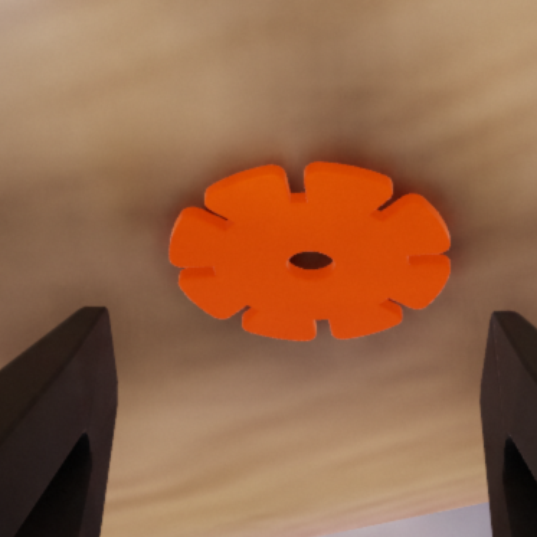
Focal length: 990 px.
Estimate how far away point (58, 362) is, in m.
0.095
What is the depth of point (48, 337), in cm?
10.2
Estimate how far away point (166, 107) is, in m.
0.101
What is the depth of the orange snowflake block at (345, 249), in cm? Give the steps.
Physical span ~ 3.3 cm
Edges: (168, 256), (450, 245)
Apparent span = sqrt((450 - 168)**2 + (256 - 245)**2) = 282 px
Depth = focal length * physical span / apparent span = 990 * 3.3 / 282 = 11.6 cm
